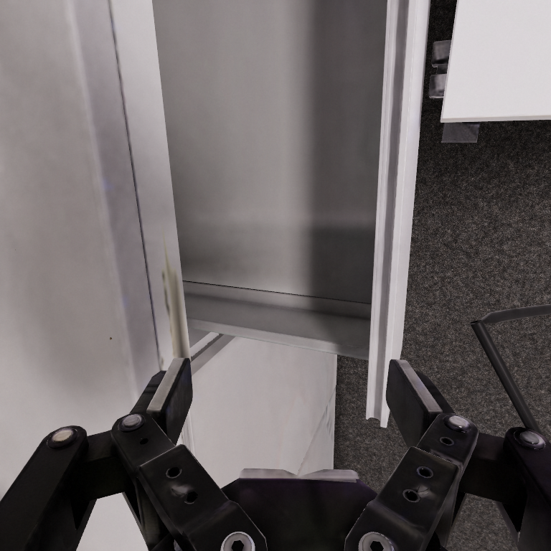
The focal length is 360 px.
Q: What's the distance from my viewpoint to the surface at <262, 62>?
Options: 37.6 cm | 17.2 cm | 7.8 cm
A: 37.6 cm
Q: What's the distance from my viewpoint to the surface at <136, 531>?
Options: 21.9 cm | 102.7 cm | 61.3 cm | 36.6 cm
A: 36.6 cm
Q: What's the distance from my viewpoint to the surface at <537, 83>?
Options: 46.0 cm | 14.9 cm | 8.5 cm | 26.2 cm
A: 26.2 cm
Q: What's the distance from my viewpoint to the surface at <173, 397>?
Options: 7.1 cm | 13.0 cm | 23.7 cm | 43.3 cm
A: 13.0 cm
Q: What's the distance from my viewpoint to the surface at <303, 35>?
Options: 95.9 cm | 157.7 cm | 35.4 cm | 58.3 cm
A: 35.4 cm
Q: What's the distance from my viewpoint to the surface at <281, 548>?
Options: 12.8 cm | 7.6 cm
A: 7.6 cm
